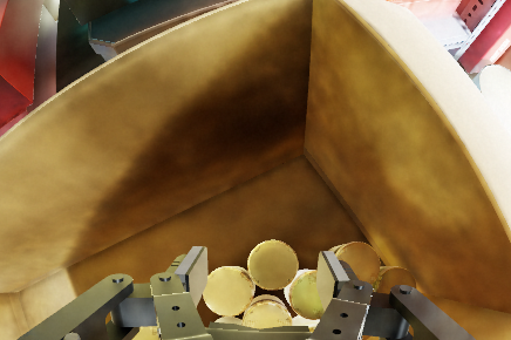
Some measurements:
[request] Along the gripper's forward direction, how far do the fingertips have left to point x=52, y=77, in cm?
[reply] 18.4
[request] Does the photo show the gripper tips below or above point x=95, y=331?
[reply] above
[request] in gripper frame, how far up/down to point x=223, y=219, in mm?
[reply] down by 33
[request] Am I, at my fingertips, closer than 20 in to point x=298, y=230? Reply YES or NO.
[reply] YES
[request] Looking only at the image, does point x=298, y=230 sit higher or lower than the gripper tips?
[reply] higher
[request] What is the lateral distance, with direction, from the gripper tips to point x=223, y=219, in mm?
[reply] left by 54
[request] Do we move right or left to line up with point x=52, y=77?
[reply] left
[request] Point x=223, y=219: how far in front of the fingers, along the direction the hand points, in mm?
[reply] 211
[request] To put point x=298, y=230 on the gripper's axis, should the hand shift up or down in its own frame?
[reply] down
